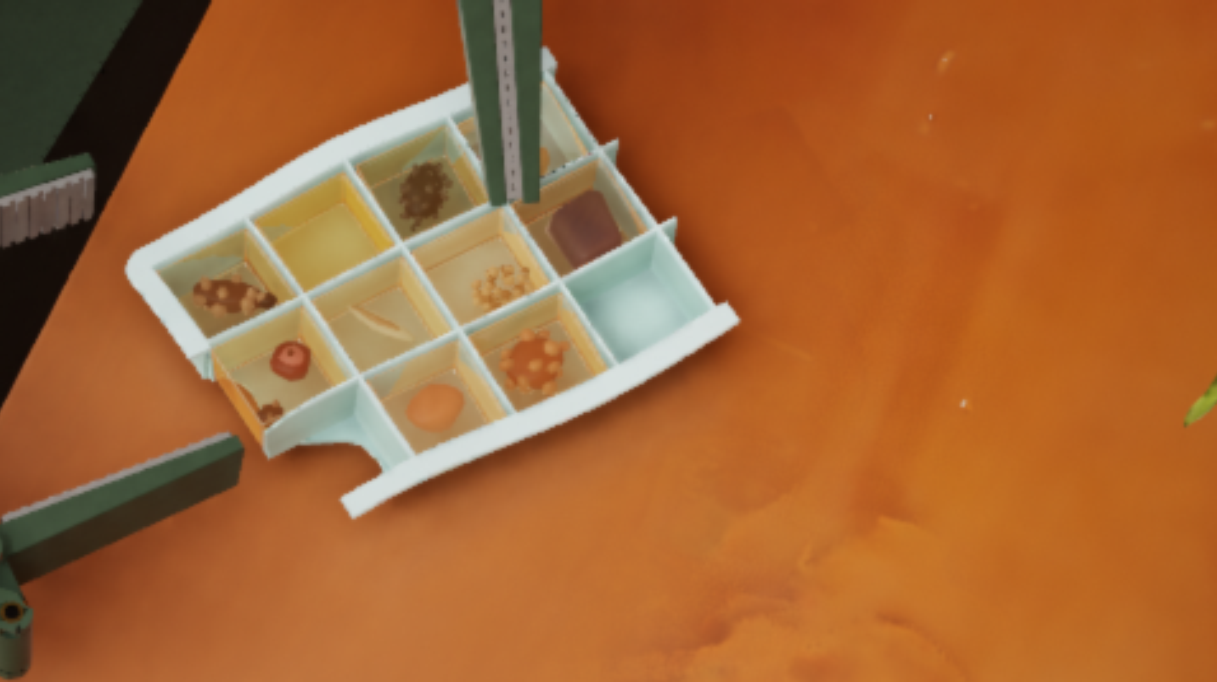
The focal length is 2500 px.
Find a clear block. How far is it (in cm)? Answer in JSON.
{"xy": [421, 403], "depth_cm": 72.3}
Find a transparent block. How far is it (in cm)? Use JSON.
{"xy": [370, 329], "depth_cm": 73.0}
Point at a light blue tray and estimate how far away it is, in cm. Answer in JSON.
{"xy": [647, 334], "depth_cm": 74.9}
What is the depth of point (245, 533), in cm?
72.9
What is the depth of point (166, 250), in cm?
73.2
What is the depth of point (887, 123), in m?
0.780
